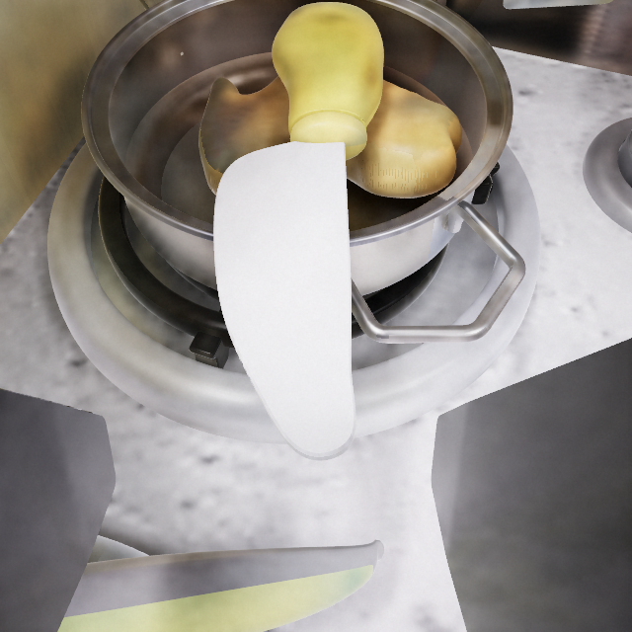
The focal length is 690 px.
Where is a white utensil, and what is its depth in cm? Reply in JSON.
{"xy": [274, 330], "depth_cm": 11.3}
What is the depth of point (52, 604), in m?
0.074
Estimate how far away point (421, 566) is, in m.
0.145
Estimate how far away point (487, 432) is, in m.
0.066
